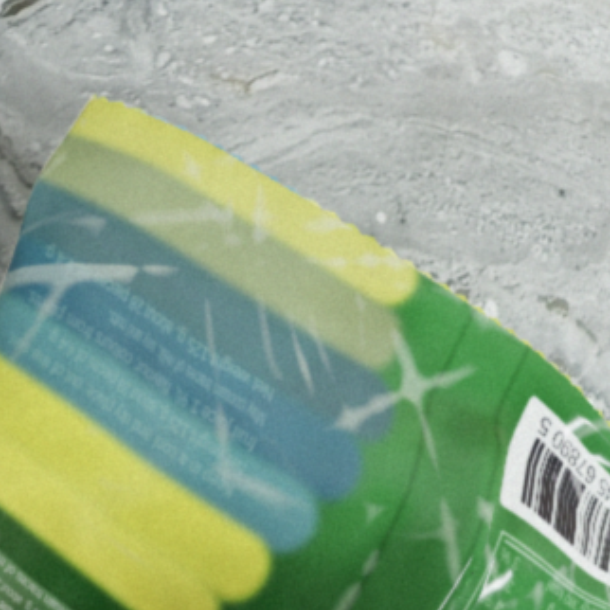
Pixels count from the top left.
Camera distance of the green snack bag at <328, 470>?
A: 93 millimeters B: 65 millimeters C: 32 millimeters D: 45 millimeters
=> B
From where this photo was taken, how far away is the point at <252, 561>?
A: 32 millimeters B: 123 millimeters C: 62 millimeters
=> C
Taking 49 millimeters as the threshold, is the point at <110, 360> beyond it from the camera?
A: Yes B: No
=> A
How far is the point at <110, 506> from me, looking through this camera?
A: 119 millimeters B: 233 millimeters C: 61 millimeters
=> C
